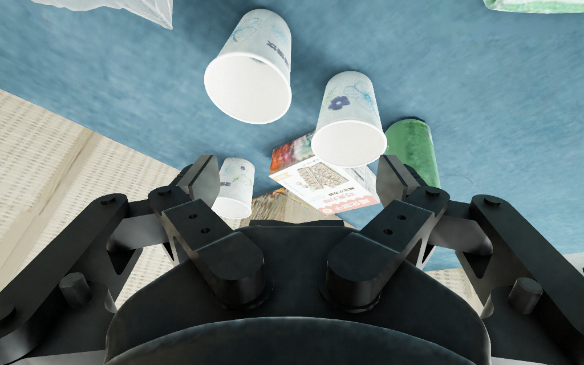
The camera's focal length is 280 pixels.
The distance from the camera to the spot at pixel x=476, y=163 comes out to 401 mm.
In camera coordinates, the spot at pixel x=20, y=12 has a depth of 286 mm.
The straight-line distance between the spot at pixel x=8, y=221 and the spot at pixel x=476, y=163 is 1155 mm.
